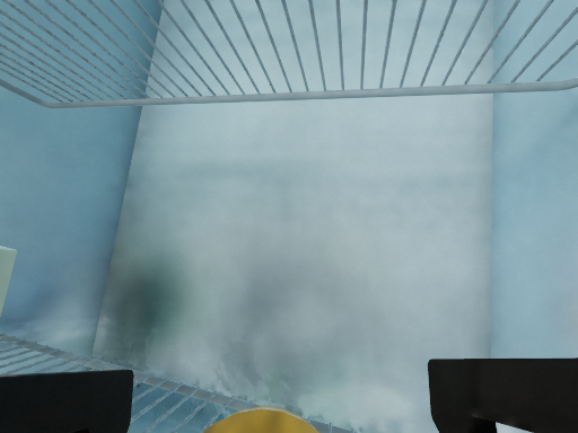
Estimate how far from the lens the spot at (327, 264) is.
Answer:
~335mm
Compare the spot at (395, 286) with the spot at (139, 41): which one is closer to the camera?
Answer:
the spot at (395, 286)
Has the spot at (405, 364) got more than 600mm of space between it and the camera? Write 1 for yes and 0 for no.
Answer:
0
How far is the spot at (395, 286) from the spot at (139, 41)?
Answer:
~550mm
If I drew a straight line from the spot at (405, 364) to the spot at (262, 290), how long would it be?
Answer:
~190mm
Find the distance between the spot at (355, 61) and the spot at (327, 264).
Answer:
~288mm
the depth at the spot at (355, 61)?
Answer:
~371mm
